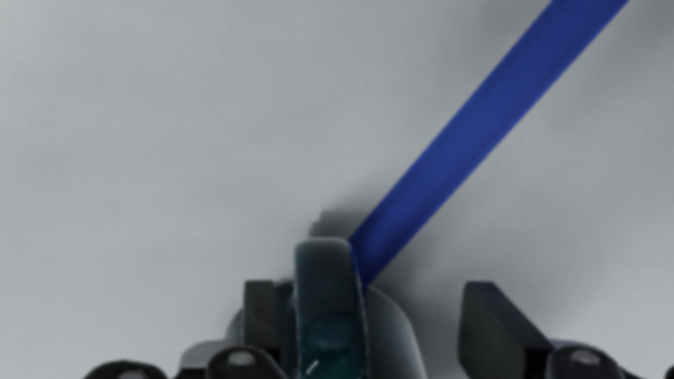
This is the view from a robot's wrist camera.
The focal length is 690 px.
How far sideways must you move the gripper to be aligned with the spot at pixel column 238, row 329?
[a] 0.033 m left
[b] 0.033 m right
[a]
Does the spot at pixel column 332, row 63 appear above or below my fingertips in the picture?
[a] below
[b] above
[b]
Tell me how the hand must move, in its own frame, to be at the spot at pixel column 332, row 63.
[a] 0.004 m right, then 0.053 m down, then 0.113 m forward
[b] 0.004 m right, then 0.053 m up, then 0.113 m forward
[b]
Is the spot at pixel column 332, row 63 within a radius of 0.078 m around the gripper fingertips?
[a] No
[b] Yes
[a]
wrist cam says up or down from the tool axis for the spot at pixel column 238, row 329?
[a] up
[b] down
[b]
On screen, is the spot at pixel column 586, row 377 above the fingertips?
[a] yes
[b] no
[b]
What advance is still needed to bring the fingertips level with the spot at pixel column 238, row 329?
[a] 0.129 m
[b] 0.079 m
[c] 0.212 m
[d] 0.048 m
[a]
